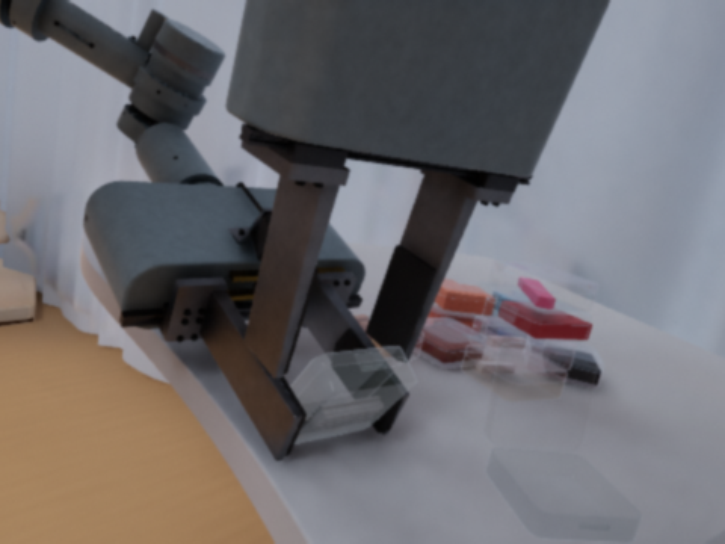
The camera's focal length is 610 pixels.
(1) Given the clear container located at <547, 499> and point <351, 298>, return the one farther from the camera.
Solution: Between the clear container located at <547, 499> and point <351, 298>, the object deeper in the scene is point <351, 298>.
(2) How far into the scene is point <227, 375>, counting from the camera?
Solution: The z-distance from the camera to point <227, 375> is 307 mm.
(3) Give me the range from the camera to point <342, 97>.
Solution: From where the picture was taken, point <342, 97> is about 203 mm away.
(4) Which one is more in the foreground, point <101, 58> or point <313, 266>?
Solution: Comparing point <101, 58> and point <313, 266>, the smaller distance from the camera belongs to point <313, 266>.
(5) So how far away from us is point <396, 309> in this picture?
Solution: The estimated depth of point <396, 309> from the camera is 308 mm.
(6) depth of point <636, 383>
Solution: Point <636, 383> appears at a camera distance of 501 mm.
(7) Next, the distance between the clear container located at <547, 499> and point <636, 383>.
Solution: In the real scene, the clear container located at <547, 499> and point <636, 383> are separated by 245 mm, point to point.
